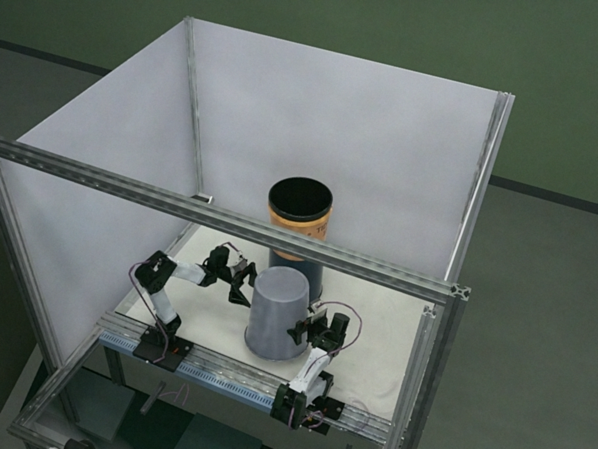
Let me know the depth of the surface at (3, 143). Give it in m. Number only.
1.66

If I'm looking through this camera, how far away is the surface at (167, 186) in m? Number only.
2.69

is the surface at (30, 277) more distant from the lens than the surface at (155, 230)
Reply YES or NO.
NO

